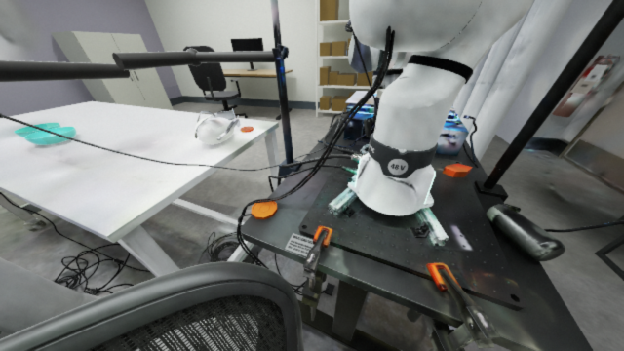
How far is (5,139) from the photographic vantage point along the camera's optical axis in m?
0.873

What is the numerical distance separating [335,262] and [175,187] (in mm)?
510

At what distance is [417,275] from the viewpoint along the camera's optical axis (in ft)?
1.055

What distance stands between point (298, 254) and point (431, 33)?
39.2cm

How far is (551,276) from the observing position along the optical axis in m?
1.025

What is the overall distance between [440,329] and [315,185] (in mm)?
382

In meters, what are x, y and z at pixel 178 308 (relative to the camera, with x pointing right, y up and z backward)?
(-0.094, -0.094, -0.130)

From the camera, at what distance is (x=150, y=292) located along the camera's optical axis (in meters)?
0.127

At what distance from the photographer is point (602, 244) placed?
1181mm

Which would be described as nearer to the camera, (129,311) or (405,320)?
(129,311)

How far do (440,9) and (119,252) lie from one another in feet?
6.054

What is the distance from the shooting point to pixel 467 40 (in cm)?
23.9

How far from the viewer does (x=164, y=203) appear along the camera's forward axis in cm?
51.2

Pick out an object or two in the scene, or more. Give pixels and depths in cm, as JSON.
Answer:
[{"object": "dark rounded cylinder", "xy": [511, 217], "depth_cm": 36.9}, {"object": "black chair", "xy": [149, 307], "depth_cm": 12.3}, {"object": "white rounded shell", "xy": [214, 136], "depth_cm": 73.1}, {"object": "orange cap", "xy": [256, 209], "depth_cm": 45.1}]

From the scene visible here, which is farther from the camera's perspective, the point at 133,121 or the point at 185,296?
the point at 133,121

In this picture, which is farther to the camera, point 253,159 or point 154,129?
point 253,159

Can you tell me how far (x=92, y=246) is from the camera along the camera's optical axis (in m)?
1.237

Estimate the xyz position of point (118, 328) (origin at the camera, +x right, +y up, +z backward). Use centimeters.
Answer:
(-12.1, -9.6, -11.5)
